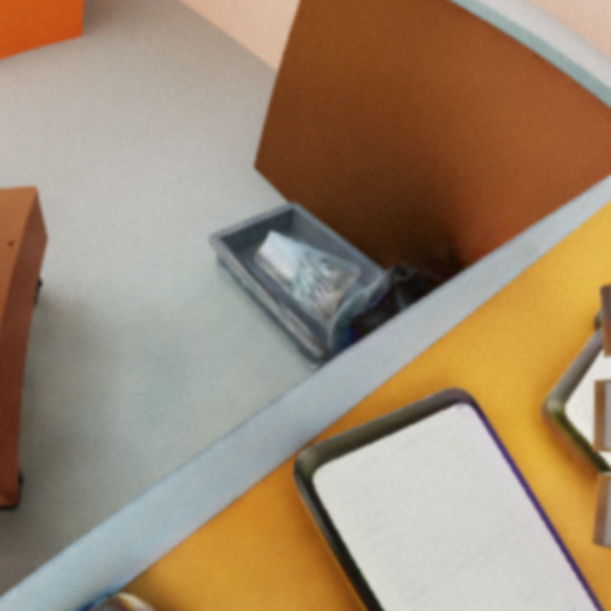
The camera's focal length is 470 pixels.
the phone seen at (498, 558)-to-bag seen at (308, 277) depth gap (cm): 95.3
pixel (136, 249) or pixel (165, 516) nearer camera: pixel (165, 516)
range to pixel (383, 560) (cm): 12.9
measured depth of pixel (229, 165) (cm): 155.9
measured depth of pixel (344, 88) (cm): 112.1
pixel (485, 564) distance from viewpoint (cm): 13.2
